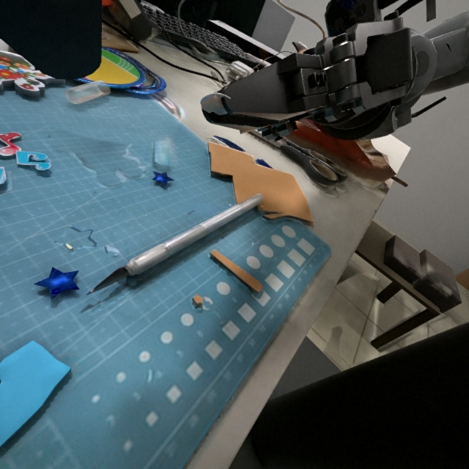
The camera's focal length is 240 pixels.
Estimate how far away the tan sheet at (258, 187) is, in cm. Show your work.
Real size ≈ 10.1 cm
Edges: (209, 164), (309, 211)
Size in the image = √((309 - 209)² + (211 - 164)²) = 110 px
Distance = focal length · real size / size in the image = 240 · 10.1 / 110 = 22.0 cm
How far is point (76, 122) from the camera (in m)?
0.173
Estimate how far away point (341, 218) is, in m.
0.252
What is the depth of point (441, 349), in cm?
24.9
